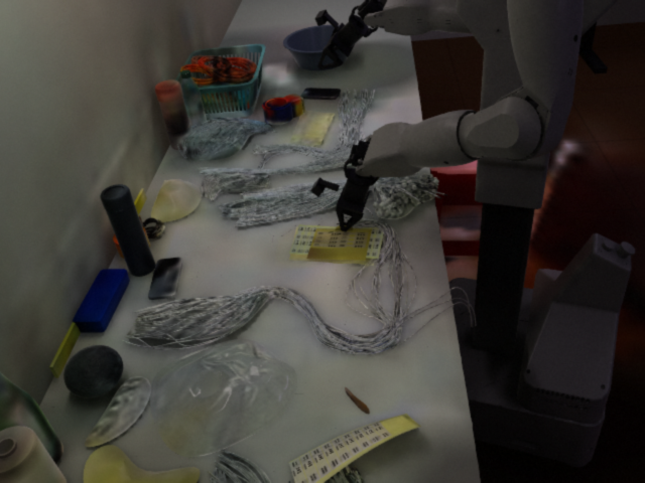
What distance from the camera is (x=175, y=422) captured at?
113.7 cm

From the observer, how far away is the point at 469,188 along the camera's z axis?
87.52 inches

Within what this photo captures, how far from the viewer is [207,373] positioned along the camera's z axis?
46.21 inches

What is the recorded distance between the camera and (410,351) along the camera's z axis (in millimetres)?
1232

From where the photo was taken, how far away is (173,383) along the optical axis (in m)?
1.192

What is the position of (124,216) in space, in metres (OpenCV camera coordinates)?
(-0.455, -0.057, 1.391)

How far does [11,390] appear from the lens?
99.5 cm

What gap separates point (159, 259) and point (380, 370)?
0.669m

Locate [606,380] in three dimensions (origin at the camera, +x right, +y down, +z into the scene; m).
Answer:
(0.723, 0.356, 1.570)

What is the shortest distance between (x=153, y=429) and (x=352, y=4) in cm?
243.1

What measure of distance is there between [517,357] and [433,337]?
26.87 inches

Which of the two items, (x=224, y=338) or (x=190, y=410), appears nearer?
(x=190, y=410)

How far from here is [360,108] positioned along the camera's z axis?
2.086 metres

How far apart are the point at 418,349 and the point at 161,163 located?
110.4 centimetres

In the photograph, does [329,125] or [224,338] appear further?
[329,125]

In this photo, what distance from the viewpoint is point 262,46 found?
228.1 centimetres

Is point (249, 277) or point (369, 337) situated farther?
point (249, 277)

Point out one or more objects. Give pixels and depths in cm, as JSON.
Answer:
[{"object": "clear plastic bag", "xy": [224, 398], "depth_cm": 113.4}, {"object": "yellow tag sheet", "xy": [348, 249], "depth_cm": 149.3}, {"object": "dark grey vacuum flask", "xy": [139, 251], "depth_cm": 145.8}]
